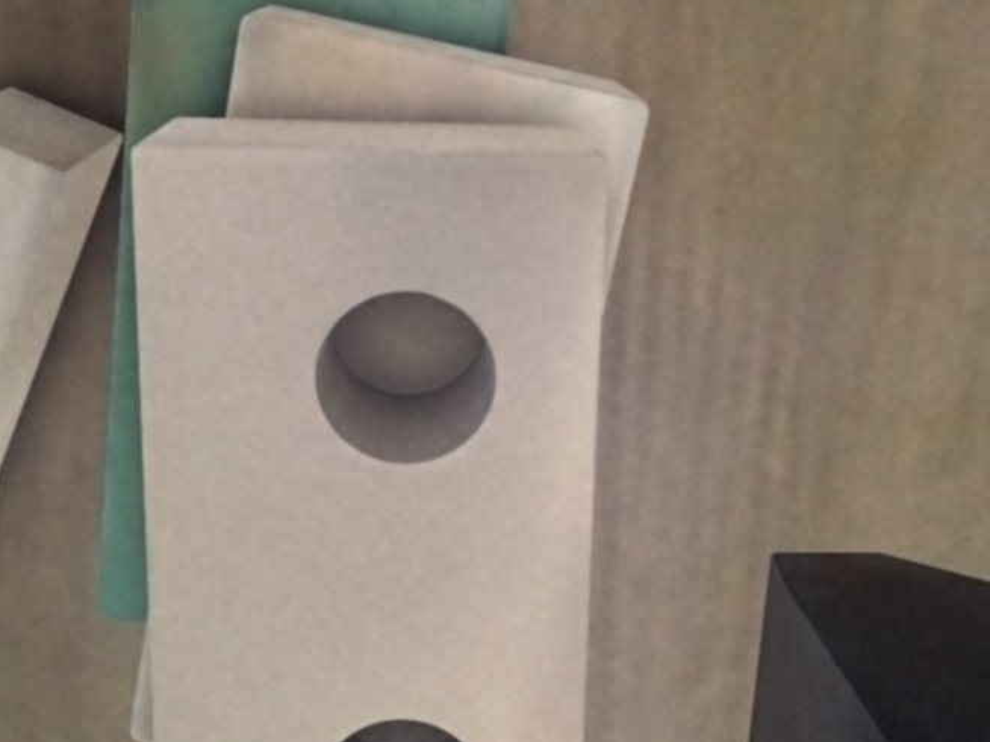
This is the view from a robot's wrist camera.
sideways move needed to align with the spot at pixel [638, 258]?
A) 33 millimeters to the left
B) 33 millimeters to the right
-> B
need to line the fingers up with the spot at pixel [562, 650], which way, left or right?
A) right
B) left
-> A
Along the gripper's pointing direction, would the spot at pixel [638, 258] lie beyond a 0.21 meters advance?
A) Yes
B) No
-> B
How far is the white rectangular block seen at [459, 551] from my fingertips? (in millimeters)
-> 12 millimeters
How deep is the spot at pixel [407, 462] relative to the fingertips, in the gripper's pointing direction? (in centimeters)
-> 0.6 centimeters
